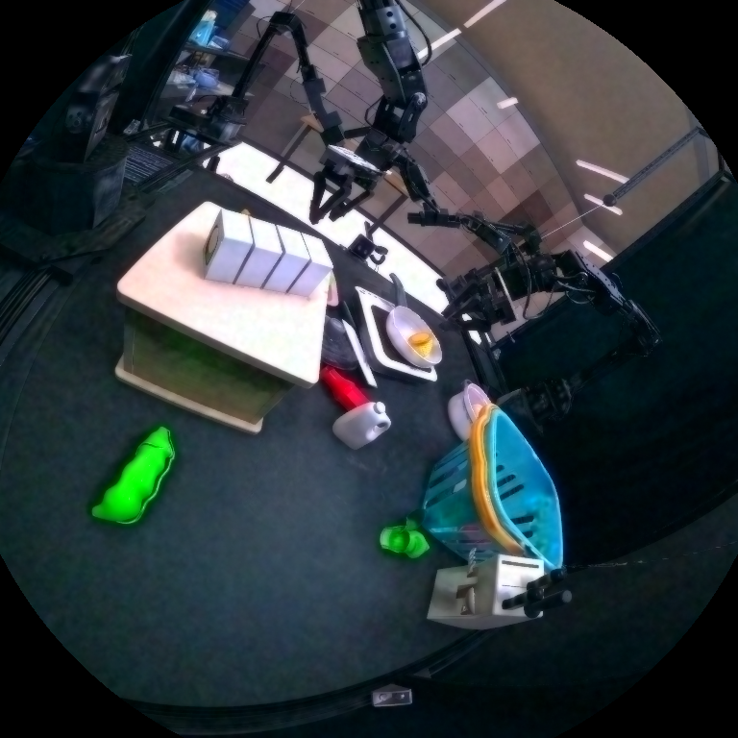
[INFO] the surface at (642, 284) vs the black handle at pixel (530, 611) nearer camera: black handle at pixel (530, 611)
[INFO] deeper of the surface at (456, 500) and the green toy vegetable at pixel (150, 456): surface at (456, 500)
[INFO] the white block at pixel (292, 243) depth from viewpoint (mm): 188
